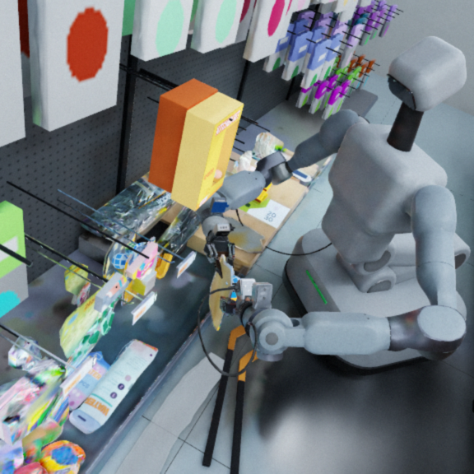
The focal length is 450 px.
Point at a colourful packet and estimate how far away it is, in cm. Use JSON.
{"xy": [61, 455], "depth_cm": 98.5}
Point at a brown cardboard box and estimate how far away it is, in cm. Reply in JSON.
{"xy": [243, 263], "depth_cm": 158.5}
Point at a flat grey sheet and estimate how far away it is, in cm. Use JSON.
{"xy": [197, 388], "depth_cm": 138.5}
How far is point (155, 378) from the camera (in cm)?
120.9
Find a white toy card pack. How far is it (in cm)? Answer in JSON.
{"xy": [114, 383], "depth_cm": 114.0}
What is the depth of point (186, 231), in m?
1.547
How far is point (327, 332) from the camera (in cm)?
91.2
